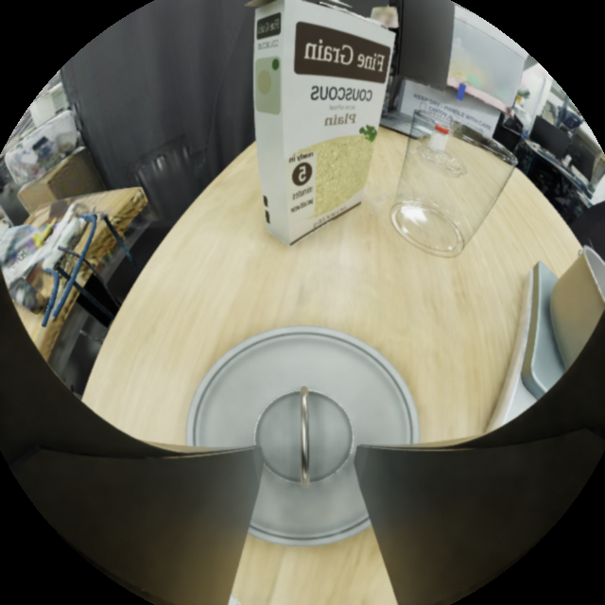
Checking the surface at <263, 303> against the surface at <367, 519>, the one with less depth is the surface at <367, 519>.
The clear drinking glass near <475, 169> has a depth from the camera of 9.8 centimetres.
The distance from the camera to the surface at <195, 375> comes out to 11.7 centimetres.
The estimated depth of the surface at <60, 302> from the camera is 18.7 centimetres.
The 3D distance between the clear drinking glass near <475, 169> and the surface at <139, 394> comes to 24.6 centimetres.
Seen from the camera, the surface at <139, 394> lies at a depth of 10.7 centimetres.
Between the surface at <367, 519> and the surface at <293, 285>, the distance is 14.4 centimetres.
